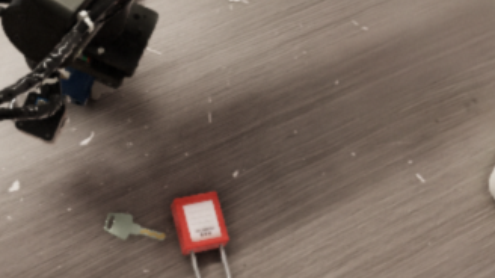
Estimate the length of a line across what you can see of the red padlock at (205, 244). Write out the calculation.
Real size ≈ 4.1 cm
Edges: (182, 251), (229, 239)
Size in pixels = √((229 − 182)² + (251 − 239)²) = 49 px
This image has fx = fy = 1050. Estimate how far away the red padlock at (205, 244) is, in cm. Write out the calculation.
Distance from the camera = focal length × real size ÷ size in pixels = 1050 × 4.1 ÷ 49 = 87.9 cm
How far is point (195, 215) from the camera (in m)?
0.90
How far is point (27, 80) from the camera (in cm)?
67.9
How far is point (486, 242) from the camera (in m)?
0.98
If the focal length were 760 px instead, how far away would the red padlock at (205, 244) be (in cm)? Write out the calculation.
Distance from the camera = focal length × real size ÷ size in pixels = 760 × 4.1 ÷ 49 = 63.6 cm
